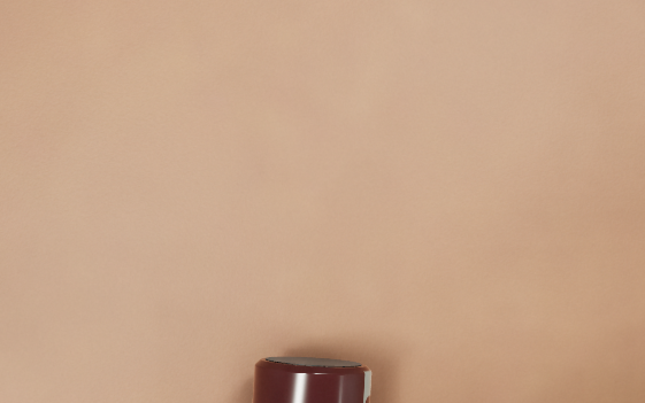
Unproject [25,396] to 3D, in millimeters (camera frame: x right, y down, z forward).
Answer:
(-82, 54, 231)

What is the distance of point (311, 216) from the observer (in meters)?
0.24

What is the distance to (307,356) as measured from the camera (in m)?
0.23

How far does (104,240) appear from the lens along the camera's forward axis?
23.6 cm

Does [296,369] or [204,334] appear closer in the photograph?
[296,369]

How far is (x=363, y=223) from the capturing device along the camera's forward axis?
236mm

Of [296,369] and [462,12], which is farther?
[462,12]

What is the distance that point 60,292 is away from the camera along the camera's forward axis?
0.23 meters

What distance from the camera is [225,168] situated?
0.780ft

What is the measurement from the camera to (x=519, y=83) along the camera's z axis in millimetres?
240

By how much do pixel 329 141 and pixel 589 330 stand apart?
0.289 ft

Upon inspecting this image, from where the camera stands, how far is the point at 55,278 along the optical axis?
23.4 cm

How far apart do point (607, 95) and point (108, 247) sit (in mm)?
146

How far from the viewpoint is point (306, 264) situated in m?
0.23

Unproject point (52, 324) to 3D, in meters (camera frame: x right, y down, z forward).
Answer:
(-0.075, 0.034, 0.233)

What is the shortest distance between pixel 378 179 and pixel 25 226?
99 millimetres

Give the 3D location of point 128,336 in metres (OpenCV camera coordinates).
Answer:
(-0.054, 0.037, 0.233)

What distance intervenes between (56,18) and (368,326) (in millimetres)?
124

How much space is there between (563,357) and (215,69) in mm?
125

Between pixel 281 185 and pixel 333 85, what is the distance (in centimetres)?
3.2
